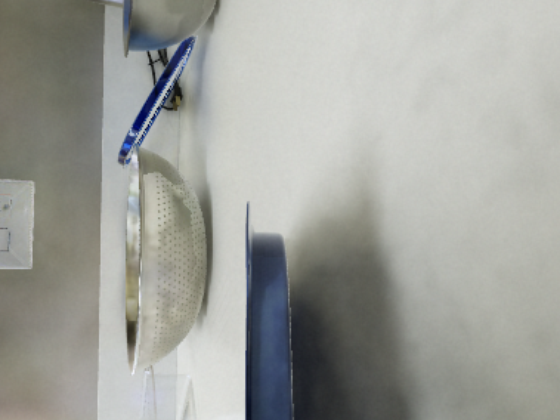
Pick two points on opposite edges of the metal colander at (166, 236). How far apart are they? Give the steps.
Actual size ≈ 20.9 cm
Edges: (166, 160), (166, 356)
Apparent size = 356 - 160 = 196 px
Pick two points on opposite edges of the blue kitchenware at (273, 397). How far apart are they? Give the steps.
Actual size ≈ 1.3 cm
Edges: (245, 397), (292, 397)
Apparent size = 292 - 245 = 47 px
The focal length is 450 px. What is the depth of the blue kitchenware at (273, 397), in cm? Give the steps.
Distance from the camera = focal length · actual size / apparent size = 450 · 1.3 / 47 = 12.4 cm
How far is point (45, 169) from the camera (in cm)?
64.5
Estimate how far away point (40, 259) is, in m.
0.640
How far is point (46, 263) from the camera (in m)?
0.642
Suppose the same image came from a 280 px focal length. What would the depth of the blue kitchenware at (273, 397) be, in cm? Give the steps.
Distance from the camera = focal length · actual size / apparent size = 280 · 1.3 / 47 = 7.7 cm
